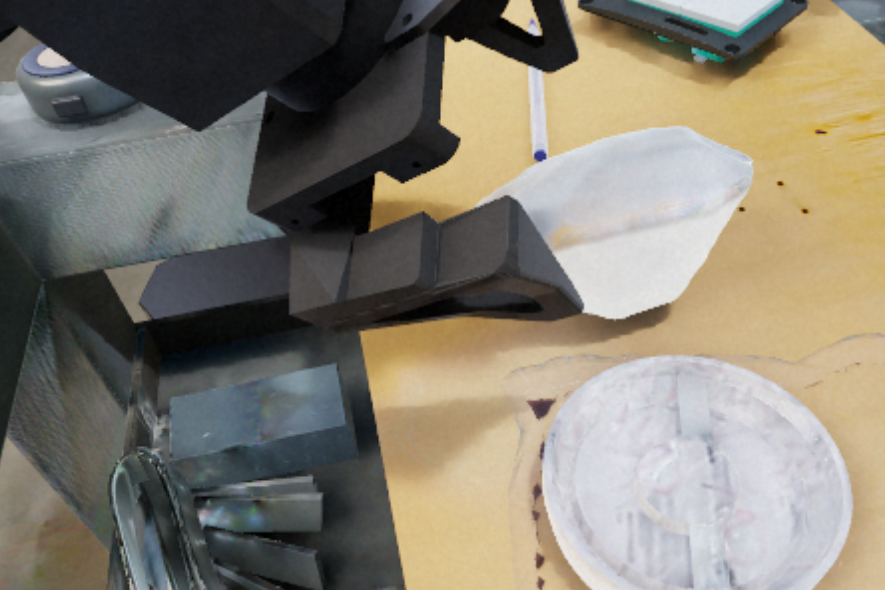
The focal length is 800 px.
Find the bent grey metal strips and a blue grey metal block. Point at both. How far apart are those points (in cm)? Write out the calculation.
Bent grey metal strips: at (122, 489), depth ≈ 57.7 cm
Blue grey metal block: at (210, 455), depth ≈ 60.9 cm
Difference across the image ≈ 5.5 cm
Depth difference = 60.9 - 57.7 = 3.2 cm
Total distance = √(difference across the image² + depth difference²) = √(5.5² + 3.2²) = 6.4 cm
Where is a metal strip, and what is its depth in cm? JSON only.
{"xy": [232, 513], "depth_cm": 59.3}
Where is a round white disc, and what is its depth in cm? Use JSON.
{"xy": [722, 471], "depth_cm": 26.9}
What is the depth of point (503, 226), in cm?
18.6
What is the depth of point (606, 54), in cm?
48.6
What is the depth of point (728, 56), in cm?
43.5
